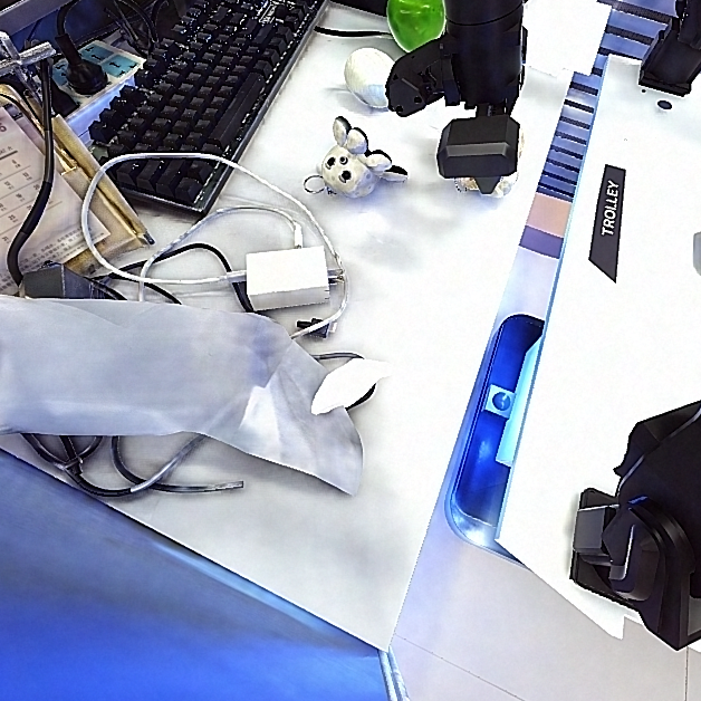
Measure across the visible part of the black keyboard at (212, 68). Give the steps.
Real span ≈ 15.0 cm
Opposite edges: (171, 33), (265, 113)
Span in pixels = √((265 − 171)² + (113 − 33)²) = 123 px
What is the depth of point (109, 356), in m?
0.277
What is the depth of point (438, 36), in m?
0.562
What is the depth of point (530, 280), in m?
1.307
